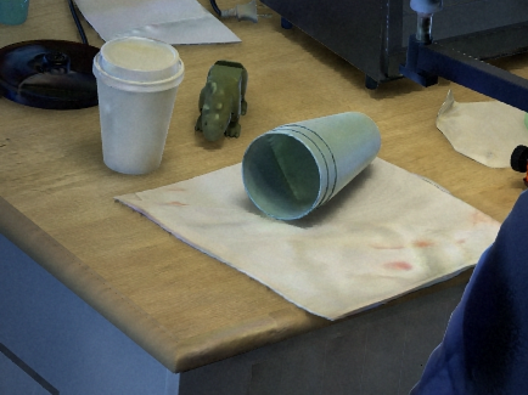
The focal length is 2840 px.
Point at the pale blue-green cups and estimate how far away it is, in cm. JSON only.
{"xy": [295, 173], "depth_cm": 282.5}
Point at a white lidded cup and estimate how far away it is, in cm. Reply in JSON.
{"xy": [151, 113], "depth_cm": 278.2}
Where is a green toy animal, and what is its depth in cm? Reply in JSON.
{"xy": [218, 96], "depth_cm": 288.9}
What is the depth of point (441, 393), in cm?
246.6
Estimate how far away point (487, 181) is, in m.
2.893
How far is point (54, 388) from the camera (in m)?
2.775
